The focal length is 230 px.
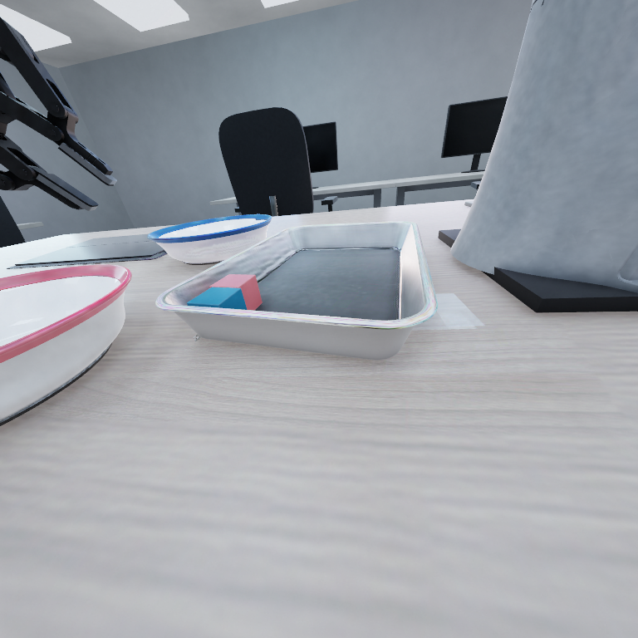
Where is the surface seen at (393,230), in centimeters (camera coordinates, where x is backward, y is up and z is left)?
(-23.2, 8.8, -7.4)

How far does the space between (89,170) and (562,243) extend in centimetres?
37.3

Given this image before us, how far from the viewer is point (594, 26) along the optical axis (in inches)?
4.12

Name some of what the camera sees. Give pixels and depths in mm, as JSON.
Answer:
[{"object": "red block", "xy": [238, 279], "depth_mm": 143}, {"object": "white dish", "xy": [215, 237], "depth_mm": 231}, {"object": "grey tray", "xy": [421, 301], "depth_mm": 94}]

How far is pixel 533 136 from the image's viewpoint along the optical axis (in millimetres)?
132

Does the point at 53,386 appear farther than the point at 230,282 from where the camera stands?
No

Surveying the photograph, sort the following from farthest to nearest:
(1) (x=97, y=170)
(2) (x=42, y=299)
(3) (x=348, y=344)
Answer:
1. (1) (x=97, y=170)
2. (2) (x=42, y=299)
3. (3) (x=348, y=344)

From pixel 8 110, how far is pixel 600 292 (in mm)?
418

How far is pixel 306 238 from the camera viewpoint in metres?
0.261

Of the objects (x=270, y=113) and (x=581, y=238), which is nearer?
(x=581, y=238)

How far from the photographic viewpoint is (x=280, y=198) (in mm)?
1324

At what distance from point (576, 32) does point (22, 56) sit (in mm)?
358

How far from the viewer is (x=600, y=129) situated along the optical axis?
111 mm

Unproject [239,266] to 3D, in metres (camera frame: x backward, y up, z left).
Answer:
(-0.175, 0.040, 0.060)

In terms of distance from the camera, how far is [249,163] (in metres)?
1.235

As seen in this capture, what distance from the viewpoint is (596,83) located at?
0.108 metres

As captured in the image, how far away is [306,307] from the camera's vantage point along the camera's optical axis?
5.74 inches

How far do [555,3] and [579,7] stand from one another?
0.051 feet
